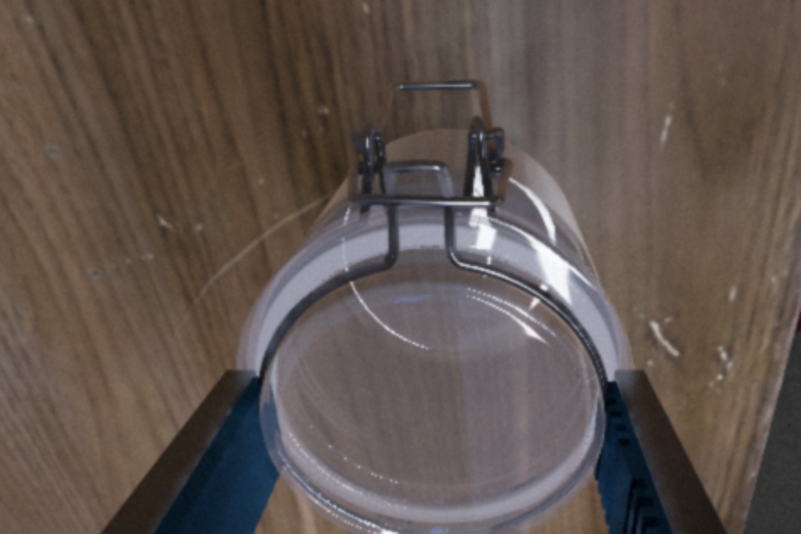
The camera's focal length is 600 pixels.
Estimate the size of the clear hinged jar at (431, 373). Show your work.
Physical size ≈ 9.7 cm
Opposite edges: (342, 527), (549, 173)
Size in the image = √((549 - 342)² + (527 - 173)²) = 410 px
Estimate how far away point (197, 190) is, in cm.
21.1
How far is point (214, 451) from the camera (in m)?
0.097
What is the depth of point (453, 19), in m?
0.184
